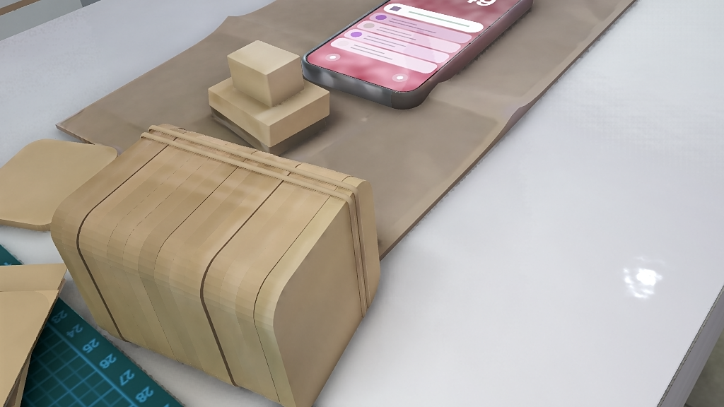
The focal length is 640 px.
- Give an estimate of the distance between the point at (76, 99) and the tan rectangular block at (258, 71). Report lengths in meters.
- 0.128 m
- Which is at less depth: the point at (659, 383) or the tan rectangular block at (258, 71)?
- the point at (659, 383)
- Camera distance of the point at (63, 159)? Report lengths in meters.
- 0.299 m
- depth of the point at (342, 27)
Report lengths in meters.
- 0.390 m
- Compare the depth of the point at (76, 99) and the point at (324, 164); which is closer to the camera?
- the point at (324, 164)
